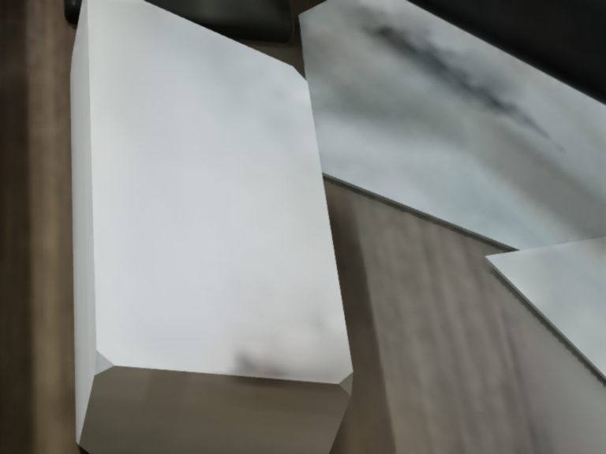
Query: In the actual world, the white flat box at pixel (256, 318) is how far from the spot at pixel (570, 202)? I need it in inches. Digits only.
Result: 5.5
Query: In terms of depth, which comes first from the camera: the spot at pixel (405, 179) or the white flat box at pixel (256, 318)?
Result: white flat box at pixel (256, 318)
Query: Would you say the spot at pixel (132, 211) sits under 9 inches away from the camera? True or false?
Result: False.
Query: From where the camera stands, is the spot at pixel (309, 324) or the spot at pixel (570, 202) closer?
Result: spot at pixel (309, 324)
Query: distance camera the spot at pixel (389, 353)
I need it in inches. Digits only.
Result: 19.0
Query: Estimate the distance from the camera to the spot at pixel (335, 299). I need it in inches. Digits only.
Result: 17.5
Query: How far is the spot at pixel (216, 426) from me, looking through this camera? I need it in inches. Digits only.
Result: 17.1
